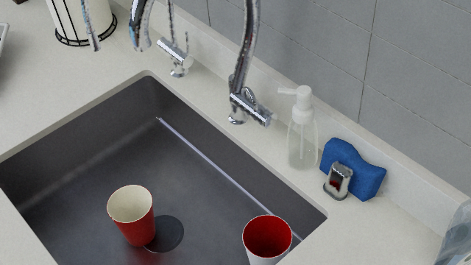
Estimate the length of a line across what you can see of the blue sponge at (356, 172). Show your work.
Physical size ≈ 11.8 cm
Edges: (323, 149), (378, 188)
Size in the image = √((378 - 323)² + (188 - 149)²) = 67 px
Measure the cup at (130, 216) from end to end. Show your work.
Physical size ≈ 12.8 cm
Edges: (128, 185), (133, 245)
Size in the image = √((133 - 128)² + (245 - 185)²) = 60 px
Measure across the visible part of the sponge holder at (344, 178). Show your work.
Physical size ≈ 4.1 cm
Edges: (327, 176), (349, 185)
Size in the image = √((349 - 327)² + (185 - 176)²) = 24 px
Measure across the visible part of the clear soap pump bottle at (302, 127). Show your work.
Physical size ≈ 5.1 cm
Edges: (287, 129), (316, 126)
Size in the image = √((316 - 287)² + (129 - 126)²) = 29 px
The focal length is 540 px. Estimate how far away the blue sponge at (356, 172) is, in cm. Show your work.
Distance from the camera = focal length × physical size / size in the image = 540 × 11.8 / 67 = 95.1 cm
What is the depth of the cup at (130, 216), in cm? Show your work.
Distance from the camera = focal length × physical size / size in the image = 540 × 12.8 / 60 = 115.2 cm
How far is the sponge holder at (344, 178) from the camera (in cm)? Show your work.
Distance from the camera = focal length × physical size / size in the image = 540 × 4.1 / 24 = 92.2 cm
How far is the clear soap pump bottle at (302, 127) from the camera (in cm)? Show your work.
Distance from the camera = focal length × physical size / size in the image = 540 × 5.1 / 29 = 95.0 cm
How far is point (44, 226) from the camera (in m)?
1.154
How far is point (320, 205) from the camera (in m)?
0.949
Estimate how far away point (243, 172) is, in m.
1.138
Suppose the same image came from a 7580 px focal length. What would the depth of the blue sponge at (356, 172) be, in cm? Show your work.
Distance from the camera = focal length × physical size / size in the image = 7580 × 11.8 / 67 = 1335.0 cm
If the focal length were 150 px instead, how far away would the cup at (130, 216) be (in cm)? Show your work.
Distance from the camera = focal length × physical size / size in the image = 150 × 12.8 / 60 = 32.0 cm
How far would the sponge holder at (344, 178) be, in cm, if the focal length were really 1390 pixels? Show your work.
Distance from the camera = focal length × physical size / size in the image = 1390 × 4.1 / 24 = 237.5 cm
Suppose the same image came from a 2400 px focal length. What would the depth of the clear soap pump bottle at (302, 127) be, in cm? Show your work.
Distance from the camera = focal length × physical size / size in the image = 2400 × 5.1 / 29 = 422.1 cm
